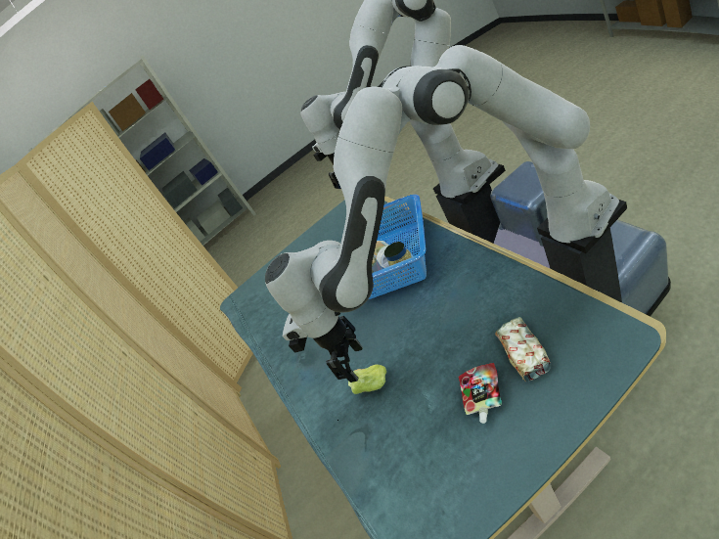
Camera-to-blue basket at pixel (421, 274) range? Answer in centimetres. Tell me briefly. -> Its depth is about 133.3cm.
Depth estimate for the yellow pouch at pixel (370, 382), please. Answer in centimetres. Tell me briefly. -> It's about 111.1cm away.
Give me the range from the camera to point (365, 452). Answer in centimetres. Tell me briefly. -> Estimated at 102.4cm.
What depth does the camera see point (408, 370) at? Answer in centimetres. Tell me briefly. -> I'd say 114.2cm.
At what distance from the camera does point (449, 181) appear? Answer in centimetres. Tell me briefly. -> Depth: 153.0cm.
